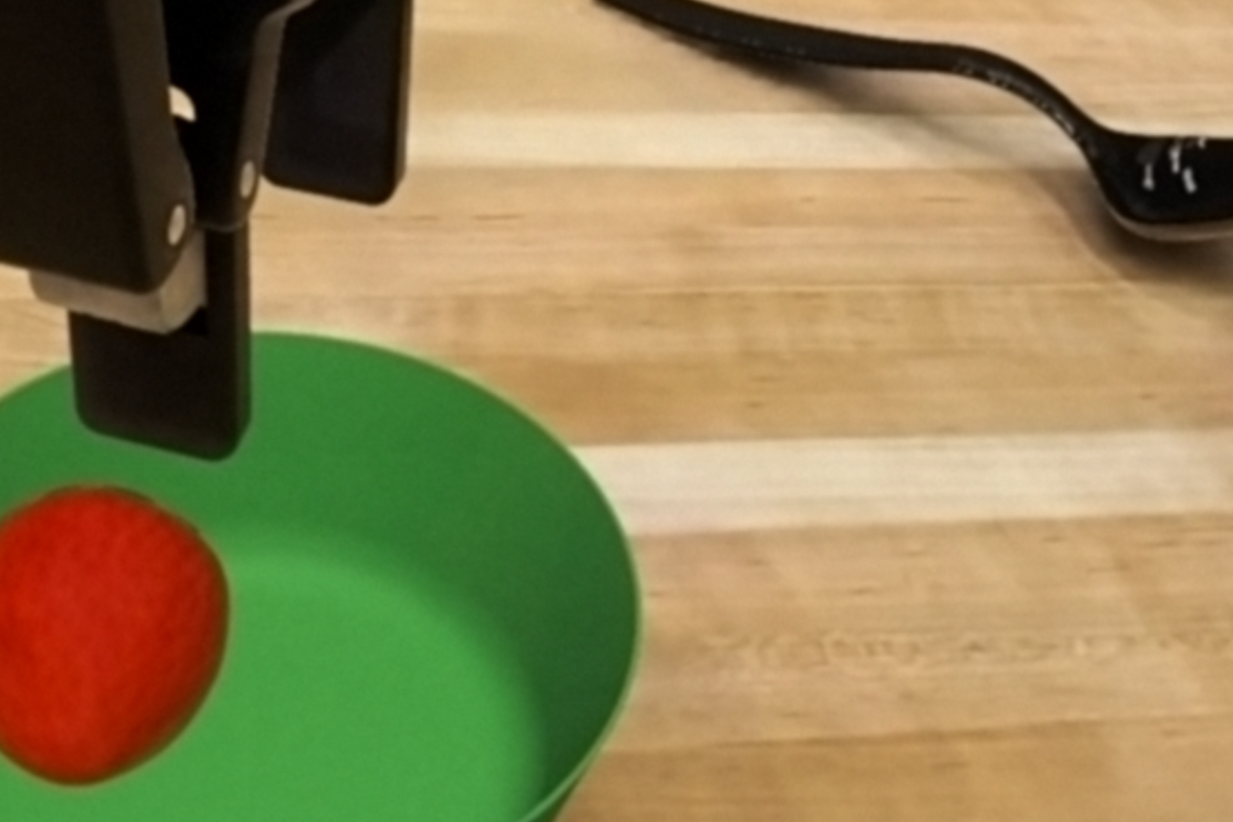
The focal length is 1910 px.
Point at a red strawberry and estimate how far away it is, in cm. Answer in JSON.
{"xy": [83, 687], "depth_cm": 28.7}
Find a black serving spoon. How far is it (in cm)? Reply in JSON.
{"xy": [1169, 205], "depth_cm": 50.3}
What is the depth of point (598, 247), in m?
0.462
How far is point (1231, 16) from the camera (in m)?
0.606
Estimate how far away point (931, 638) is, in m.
0.368
